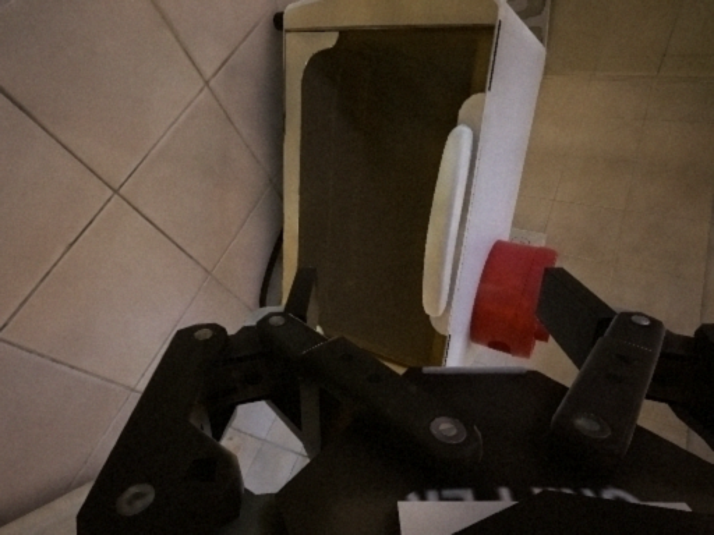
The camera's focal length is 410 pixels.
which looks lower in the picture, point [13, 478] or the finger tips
point [13, 478]
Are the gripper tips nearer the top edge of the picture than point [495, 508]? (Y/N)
Y
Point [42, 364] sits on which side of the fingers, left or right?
left
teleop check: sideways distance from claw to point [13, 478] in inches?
left 9.8
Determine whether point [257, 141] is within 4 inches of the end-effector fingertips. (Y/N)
N
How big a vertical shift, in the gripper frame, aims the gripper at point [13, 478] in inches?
down 6.2
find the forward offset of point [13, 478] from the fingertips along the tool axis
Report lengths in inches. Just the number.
1.4
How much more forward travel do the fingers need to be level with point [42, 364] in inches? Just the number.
2.5
